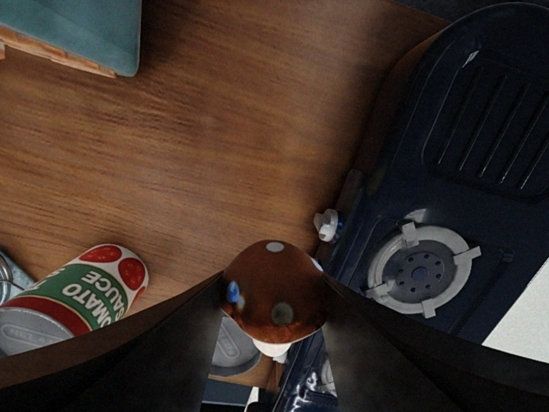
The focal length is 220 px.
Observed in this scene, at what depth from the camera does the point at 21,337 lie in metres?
0.15

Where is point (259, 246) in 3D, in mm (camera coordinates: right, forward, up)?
(-7, 101, -18)

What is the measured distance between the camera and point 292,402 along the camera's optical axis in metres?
0.22

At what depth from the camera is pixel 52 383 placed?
0.03 m

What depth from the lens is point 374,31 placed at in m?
0.16

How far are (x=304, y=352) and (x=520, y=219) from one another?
19.6 centimetres

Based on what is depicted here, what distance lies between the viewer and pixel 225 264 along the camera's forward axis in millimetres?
220

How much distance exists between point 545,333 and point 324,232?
1789mm

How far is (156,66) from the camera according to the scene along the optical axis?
0.17 meters

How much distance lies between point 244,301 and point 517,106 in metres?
0.20

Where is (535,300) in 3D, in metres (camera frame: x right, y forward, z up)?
(1.275, 1.073, -0.462)

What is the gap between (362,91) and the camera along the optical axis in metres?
0.17

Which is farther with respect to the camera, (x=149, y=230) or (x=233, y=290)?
(x=149, y=230)

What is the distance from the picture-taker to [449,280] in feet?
0.57

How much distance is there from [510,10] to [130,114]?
25.3 cm

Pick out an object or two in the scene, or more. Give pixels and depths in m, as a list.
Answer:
- light blue folded cloth (22, 276): 0.216 m
- toy mushroom (266, 285): 0.084 m

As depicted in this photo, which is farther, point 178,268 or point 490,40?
point 178,268

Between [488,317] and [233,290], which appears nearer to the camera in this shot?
[233,290]
